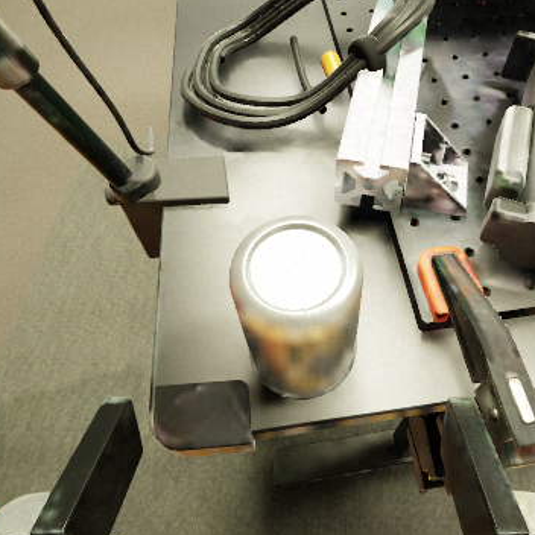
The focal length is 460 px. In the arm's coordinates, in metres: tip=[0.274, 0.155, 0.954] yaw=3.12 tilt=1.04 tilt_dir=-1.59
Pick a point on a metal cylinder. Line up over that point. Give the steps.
Metal cylinder: pixel (306, 333)
Where the gripper would land: (318, 522)
Gap right in the picture ≈ 0.003 m
Gap up in the picture ≈ 0.023 m
Picture right, in the arm's axes = (cos(yaw), sin(yaw)) = (cos(3.12), sin(3.12)) = (-1.000, 0.022)
Picture up, in the arm's axes = (-sin(yaw), cos(yaw)) = (-0.022, -1.000)
Move = gap right · picture right + gap up · picture up = 0.003 · (-1.000, 0.022) + 0.023 · (-0.022, -1.000) = (-0.004, -0.023) m
New position = tip + move = (0.274, 0.155) + (-0.004, -0.023) = (0.270, 0.132) m
Distance to move = √((-0.004)² + (-0.023)²) = 0.023 m
Lined up before the move (within 0.02 m)? 0.023 ≥ 0.02, so no
